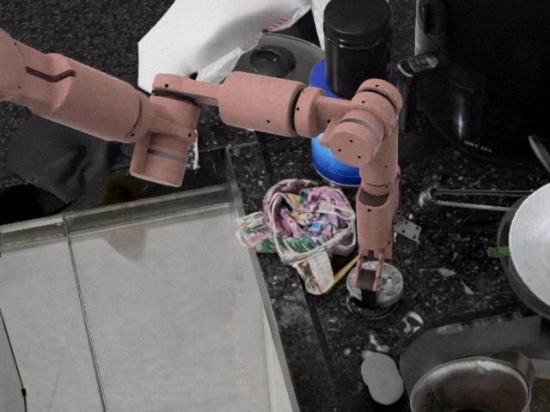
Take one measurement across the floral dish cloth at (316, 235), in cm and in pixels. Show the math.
Actual span ~ 14.1 cm
Endpoints: (263, 199), (346, 256)
Apparent span = sqrt((346 - 263)**2 + (256 - 199)**2) = 101 px
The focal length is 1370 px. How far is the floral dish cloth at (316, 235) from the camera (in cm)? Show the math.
Depth = focal length * actual span / apparent span = 1370 * 14.1 / 101 = 191.3 cm
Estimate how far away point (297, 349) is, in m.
1.800
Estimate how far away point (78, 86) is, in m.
1.529
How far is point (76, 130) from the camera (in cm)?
208.8
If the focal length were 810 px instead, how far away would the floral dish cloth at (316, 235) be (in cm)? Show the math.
Depth = focal length * actual span / apparent span = 810 * 14.1 / 101 = 113.1 cm
